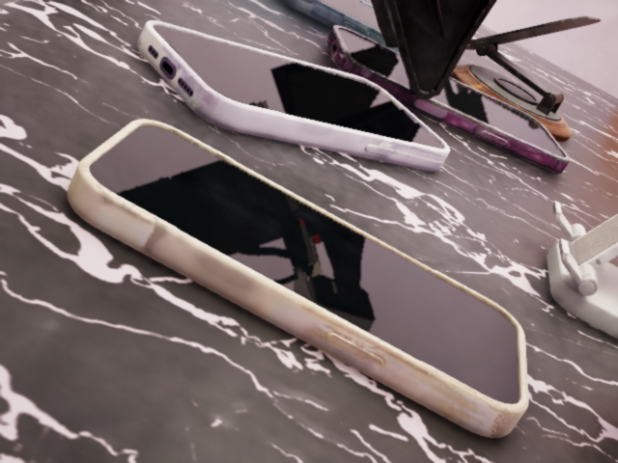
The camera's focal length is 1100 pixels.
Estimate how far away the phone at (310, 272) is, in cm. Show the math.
Real span ≈ 15.1 cm
Edge pixels: (90, 153), (528, 391)
Apparent span = √((528 - 90)² + (391 - 153)²) = 498 px
Distance from the camera = focal length · real span / apparent span = 1100 · 15.1 / 498 = 33.4 cm
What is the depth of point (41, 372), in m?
0.247
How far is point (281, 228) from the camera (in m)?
0.352
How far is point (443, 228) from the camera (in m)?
0.466
